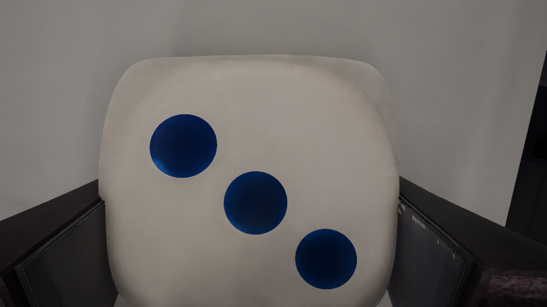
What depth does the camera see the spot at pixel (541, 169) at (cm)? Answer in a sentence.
The distance from the camera to the spot at pixel (541, 169) comes out to 87.5 centimetres.
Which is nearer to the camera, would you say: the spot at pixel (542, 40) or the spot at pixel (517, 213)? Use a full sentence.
Checking the spot at pixel (542, 40) against the spot at pixel (517, 213), the one with less depth is the spot at pixel (542, 40).
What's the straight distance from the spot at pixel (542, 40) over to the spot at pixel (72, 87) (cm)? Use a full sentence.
The distance of the spot at pixel (542, 40) from the spot at pixel (72, 87) is about 19.9 centimetres.
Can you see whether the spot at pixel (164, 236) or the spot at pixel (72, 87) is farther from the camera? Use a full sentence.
For the spot at pixel (164, 236) versus the spot at pixel (72, 87), the deeper object is the spot at pixel (72, 87).
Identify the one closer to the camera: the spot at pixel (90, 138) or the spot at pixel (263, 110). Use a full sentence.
In this photo, of the spot at pixel (90, 138) and the spot at pixel (263, 110), the one closer to the camera is the spot at pixel (263, 110).
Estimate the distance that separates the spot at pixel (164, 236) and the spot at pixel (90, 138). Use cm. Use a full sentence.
The real-world distance between the spot at pixel (164, 236) and the spot at pixel (90, 138) is approximately 10.0 centimetres.
